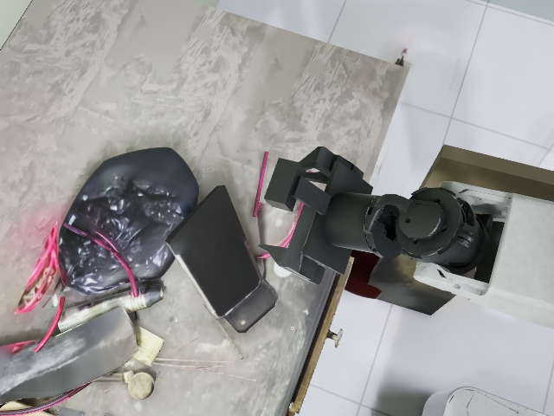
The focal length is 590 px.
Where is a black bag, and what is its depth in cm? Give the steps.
Pixel: (138, 197)
Edges: (96, 293), (157, 147)
Span in the image = sqrt((157 - 96)^2 + (293 - 147)^2) = 158 px
True span: about 21.2 cm
Distance = focal length * true span / span in the image = 590 * 21.2 / 158 = 79.2 cm
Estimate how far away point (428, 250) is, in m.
0.499
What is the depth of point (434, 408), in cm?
124.9
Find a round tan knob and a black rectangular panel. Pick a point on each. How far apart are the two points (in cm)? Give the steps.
Round tan knob: at (136, 389), depth: about 73.1 cm
Black rectangular panel: at (211, 239), depth: about 72.4 cm
Gap in the image plane: about 20.7 cm
Depth gap = 73.1 - 72.4 = 0.7 cm
Total distance = sqrt(gap in the image plane^2 + depth gap^2) = sqrt(20.7^2 + 0.7^2) = 20.7 cm
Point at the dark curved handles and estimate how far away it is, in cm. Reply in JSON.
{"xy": [41, 408], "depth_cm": 70.1}
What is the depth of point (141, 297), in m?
0.767
